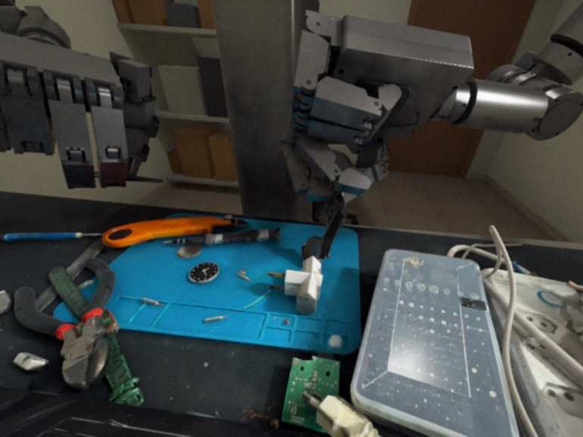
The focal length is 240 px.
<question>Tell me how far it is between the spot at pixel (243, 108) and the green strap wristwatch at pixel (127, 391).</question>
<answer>Approx. 42.2 centimeters.</answer>
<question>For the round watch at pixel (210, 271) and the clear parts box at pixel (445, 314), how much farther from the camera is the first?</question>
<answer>Approx. 12.3 centimeters.</answer>
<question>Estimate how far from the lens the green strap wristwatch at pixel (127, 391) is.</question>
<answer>Approx. 19.9 centimeters.</answer>
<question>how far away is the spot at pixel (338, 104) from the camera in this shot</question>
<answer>Approx. 18.4 centimeters.</answer>
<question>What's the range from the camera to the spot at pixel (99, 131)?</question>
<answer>Approx. 29.3 centimeters.</answer>
